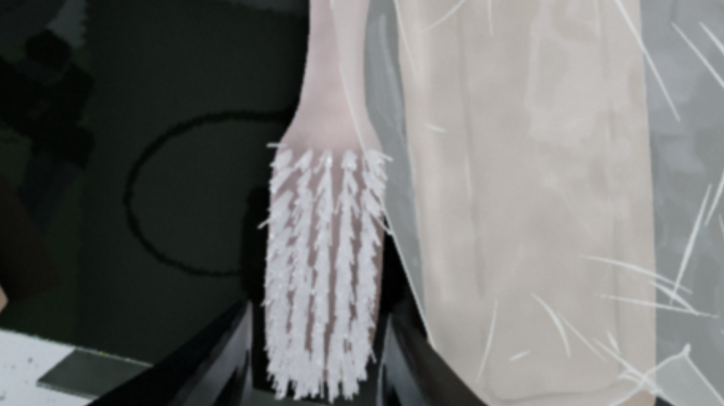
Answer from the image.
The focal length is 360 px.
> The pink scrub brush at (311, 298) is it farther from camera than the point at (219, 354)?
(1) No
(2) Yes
(2) Yes
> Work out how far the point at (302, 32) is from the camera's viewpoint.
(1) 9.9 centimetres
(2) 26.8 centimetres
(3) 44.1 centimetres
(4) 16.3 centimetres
(1) 9.9 centimetres
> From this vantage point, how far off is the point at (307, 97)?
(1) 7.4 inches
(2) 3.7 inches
(2) 3.7 inches
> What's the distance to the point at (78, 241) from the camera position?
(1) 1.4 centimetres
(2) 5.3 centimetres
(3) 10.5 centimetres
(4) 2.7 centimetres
(3) 10.5 centimetres
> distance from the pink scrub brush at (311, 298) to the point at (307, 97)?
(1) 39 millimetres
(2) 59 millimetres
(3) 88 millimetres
(2) 59 millimetres
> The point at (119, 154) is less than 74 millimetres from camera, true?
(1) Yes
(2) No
(2) No
